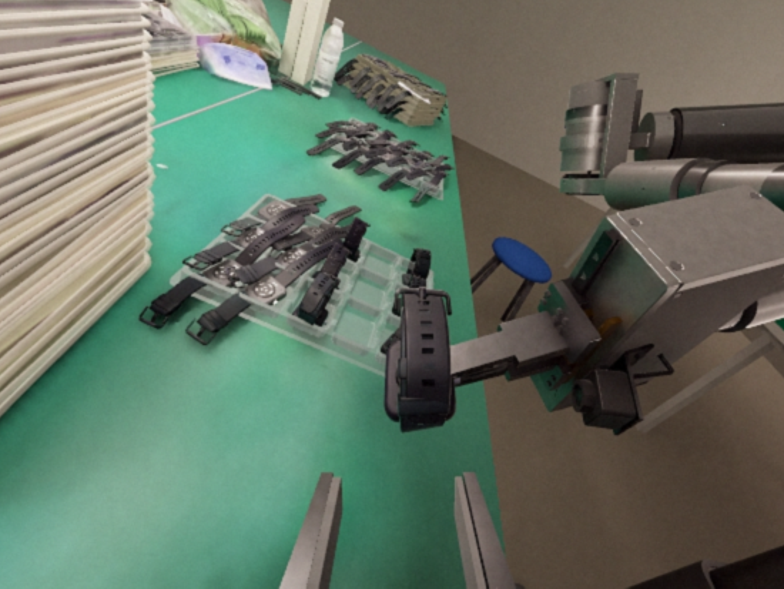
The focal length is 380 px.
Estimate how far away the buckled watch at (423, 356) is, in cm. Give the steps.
Actual size ≈ 6.5 cm
Edges: (420, 430), (426, 288)
Size in pixels = sqrt((426 - 420)^2 + (430 - 288)^2) = 142 px
Depth = focal length * actual size / size in pixels = 380 * 6.5 / 142 = 17.4 cm
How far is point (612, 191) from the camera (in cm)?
45.6
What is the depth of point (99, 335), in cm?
34.2
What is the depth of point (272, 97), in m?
0.98
